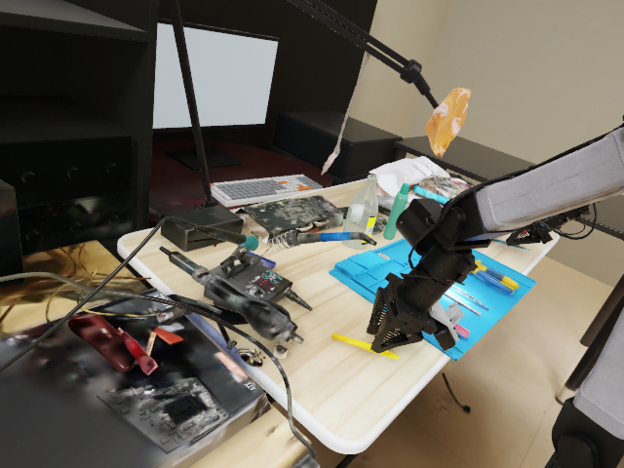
Query: Determine whether the soldering iron at [351, 235] is located at a distance greater than 90 cm from the camera. (yes/no)
Result: no
Query: Determine whether the spot at [600, 379] is located at a distance greater than 20 cm from the camera. (yes/no)
Result: yes
Query: Determine whether the hot air gun at [263, 310] is located at a distance greater than 100 cm from the camera. (yes/no)
Result: no
Query: Determine whether the black soldering station at [259, 275] is located at a distance greater than 30 cm from the camera. (yes/no)
Result: yes
